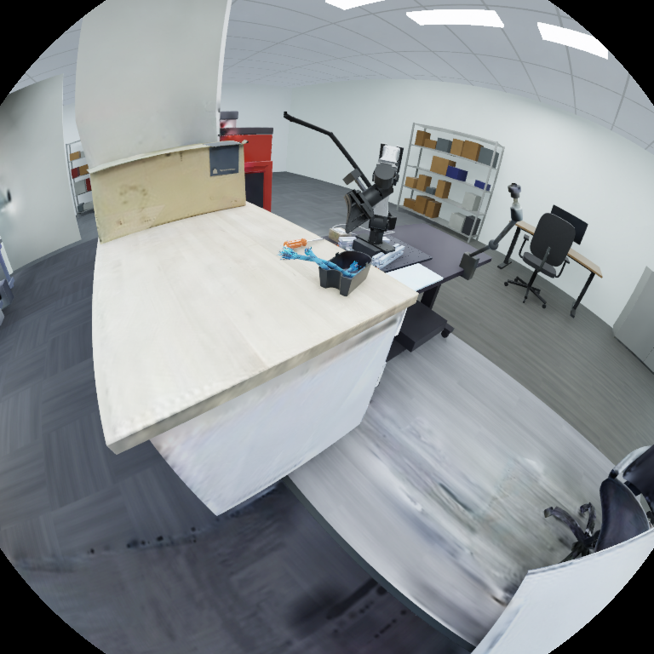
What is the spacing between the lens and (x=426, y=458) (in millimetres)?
1213

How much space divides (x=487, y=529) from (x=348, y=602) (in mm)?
732

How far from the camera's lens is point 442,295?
2473mm

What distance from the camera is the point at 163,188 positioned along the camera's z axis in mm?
940

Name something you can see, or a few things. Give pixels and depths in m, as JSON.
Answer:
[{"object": "black container", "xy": [326, 281], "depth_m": 0.692}, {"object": "brown cardboard box", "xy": [145, 204], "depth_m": 0.921}]

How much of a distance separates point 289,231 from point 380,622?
1625 millimetres

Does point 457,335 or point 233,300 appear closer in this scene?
point 233,300

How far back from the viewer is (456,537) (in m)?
0.88

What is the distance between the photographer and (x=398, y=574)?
76.4cm

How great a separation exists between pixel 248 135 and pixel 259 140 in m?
0.10

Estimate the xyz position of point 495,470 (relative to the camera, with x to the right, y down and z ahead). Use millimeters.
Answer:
(918, 784, 1144)

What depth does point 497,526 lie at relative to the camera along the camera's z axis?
2.934 feet

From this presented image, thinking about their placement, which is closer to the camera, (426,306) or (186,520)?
(186,520)

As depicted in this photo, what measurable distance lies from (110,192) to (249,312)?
0.91 m

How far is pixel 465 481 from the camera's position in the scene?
3.628ft

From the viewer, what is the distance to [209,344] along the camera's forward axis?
513mm

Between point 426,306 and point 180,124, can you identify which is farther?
point 426,306

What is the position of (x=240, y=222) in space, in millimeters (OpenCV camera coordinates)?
(-370, -447, 1067)
